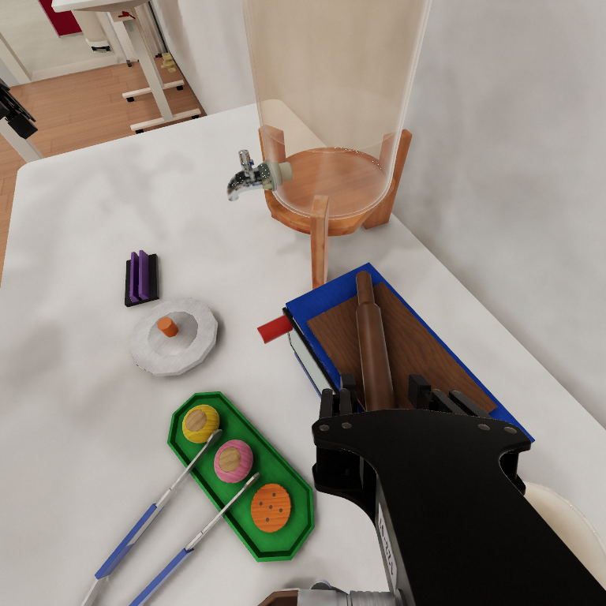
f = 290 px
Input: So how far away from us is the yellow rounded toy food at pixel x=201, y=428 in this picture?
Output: Approximately 28.0 centimetres.
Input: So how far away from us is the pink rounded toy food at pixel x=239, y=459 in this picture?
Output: Approximately 26.4 centimetres.
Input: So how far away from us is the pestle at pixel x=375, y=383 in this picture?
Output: Approximately 19.0 centimetres.
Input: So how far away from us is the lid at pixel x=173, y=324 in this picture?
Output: Approximately 33.7 centimetres.
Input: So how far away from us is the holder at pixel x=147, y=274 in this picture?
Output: Approximately 41.8 centimetres.
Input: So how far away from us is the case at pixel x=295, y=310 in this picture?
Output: Approximately 24.9 centimetres.
